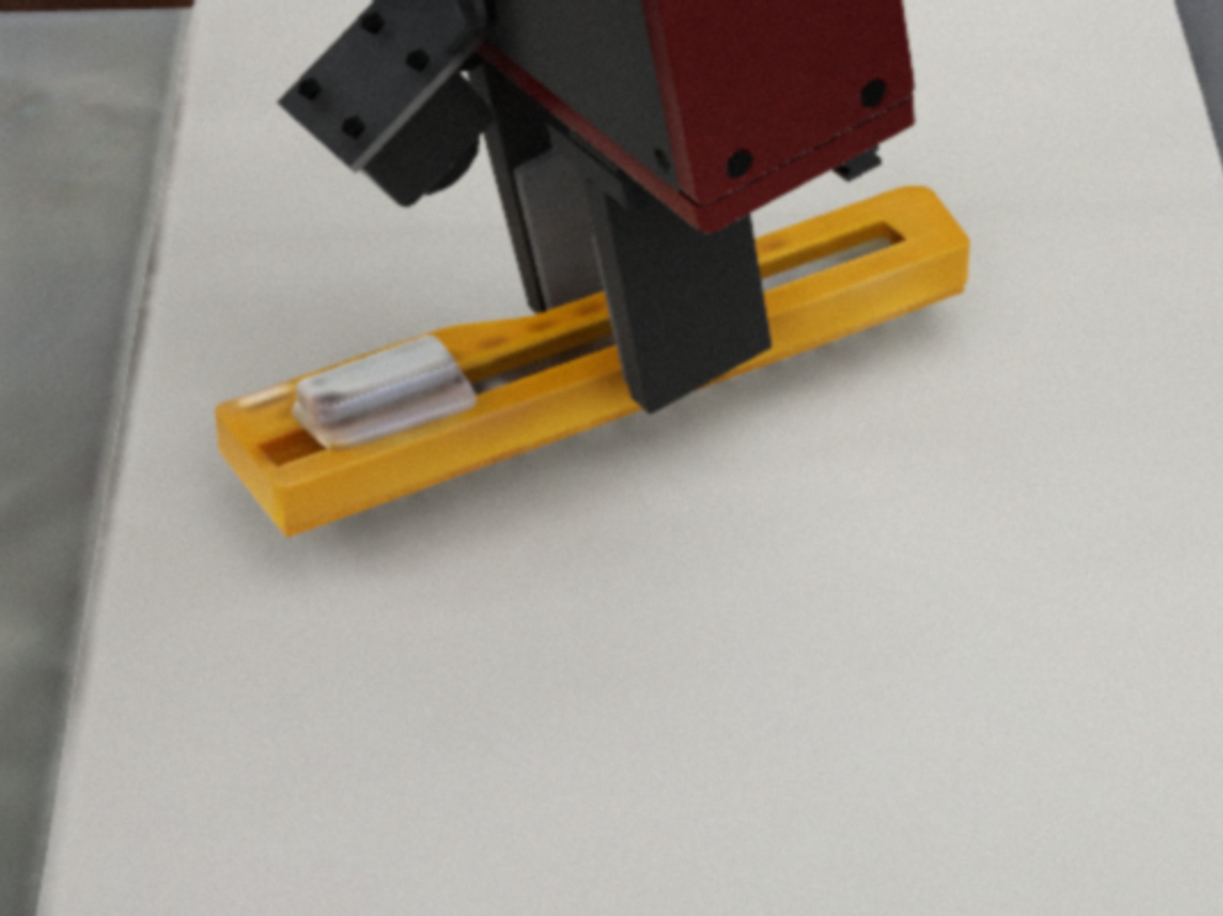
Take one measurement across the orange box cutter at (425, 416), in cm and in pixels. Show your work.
Actual size ≈ 2.7 cm
Endpoints: (401, 342), (447, 479)
Apparent size = √((447 - 401)² + (479 - 342)²) = 145 px
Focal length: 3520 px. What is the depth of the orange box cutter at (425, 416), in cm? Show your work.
Depth = focal length × actual size / apparent size = 3520 × 2.7 / 145 = 65.5 cm
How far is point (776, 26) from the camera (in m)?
0.557
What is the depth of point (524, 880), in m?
0.584
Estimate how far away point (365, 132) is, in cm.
60.4
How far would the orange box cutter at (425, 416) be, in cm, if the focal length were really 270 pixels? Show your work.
Depth = focal length × actual size / apparent size = 270 × 2.7 / 145 = 5.0 cm
